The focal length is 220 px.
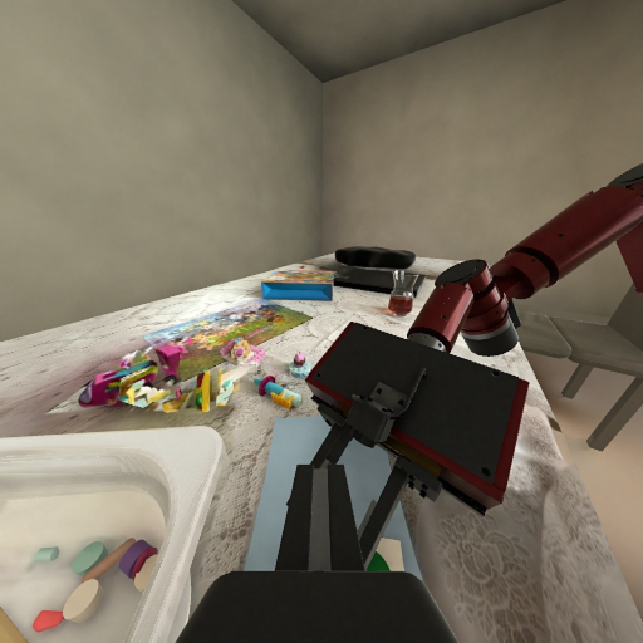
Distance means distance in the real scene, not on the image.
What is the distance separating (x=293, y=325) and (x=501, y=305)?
0.373 metres

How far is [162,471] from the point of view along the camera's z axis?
0.424 ft

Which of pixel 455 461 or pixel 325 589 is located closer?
pixel 325 589

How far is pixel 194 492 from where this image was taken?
119mm

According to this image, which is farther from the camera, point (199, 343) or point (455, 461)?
point (199, 343)

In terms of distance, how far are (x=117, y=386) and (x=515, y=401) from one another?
40.4 centimetres

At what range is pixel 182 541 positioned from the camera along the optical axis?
101 mm

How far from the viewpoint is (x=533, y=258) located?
252 mm

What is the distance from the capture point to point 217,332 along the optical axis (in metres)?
0.475

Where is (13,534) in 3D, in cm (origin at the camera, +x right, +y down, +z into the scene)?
(-21.3, 14.7, 15.0)

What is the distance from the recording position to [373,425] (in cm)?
13.3

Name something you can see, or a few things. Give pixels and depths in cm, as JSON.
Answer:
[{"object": "black bag", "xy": [377, 253], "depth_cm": 105.5}, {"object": "purple round brick", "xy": [129, 568], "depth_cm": 14.4}, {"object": "jigsaw puzzle", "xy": [209, 329], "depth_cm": 48.6}, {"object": "magenta toy build", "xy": [140, 367], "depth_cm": 31.0}]

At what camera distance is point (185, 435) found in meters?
0.150

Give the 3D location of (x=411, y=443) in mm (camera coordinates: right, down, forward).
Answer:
(60, 81, 145)

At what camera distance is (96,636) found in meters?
0.128

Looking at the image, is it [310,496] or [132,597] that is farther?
[132,597]

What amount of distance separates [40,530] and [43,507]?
0.026 metres

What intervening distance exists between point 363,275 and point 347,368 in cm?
72.8
